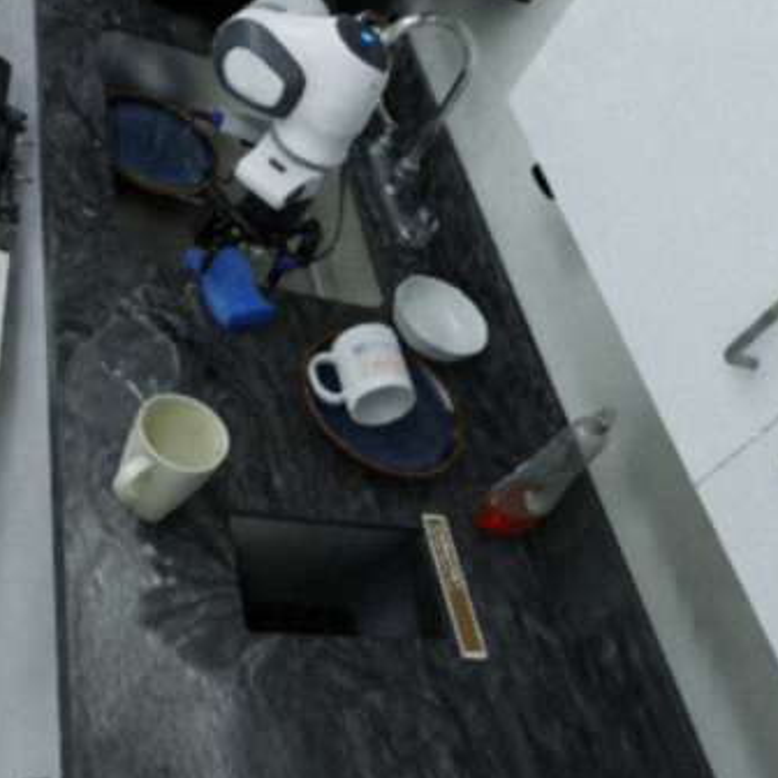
How wide does the white mug at (371,360) measure, in centimeters?
Answer: About 11.2 cm.
How wide does the white bowl measure, in centimeters?
Answer: About 13.8 cm.
Where along the depth axis is the white bowl, counting from the camera, in centimeters?
Answer: About 142.2 cm.
At what distance from the camera does the clear glass at (105,401) appear, in centimeters?
Answer: About 99.8 cm.
